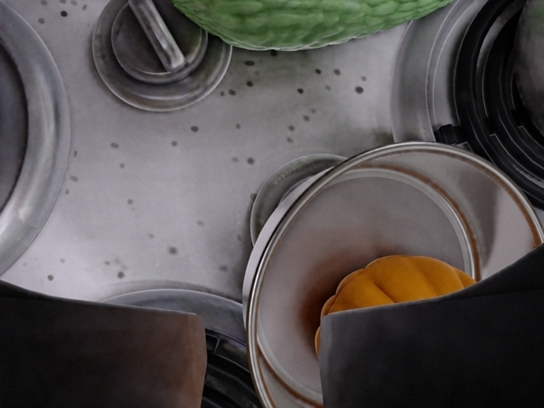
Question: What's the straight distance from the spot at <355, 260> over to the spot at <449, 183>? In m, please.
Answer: 0.038 m

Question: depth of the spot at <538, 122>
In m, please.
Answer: 0.158 m

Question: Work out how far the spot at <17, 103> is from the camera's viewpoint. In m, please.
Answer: 0.180 m

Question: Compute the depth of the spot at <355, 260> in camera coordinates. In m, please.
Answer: 0.161 m

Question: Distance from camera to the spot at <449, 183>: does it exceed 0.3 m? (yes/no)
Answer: No

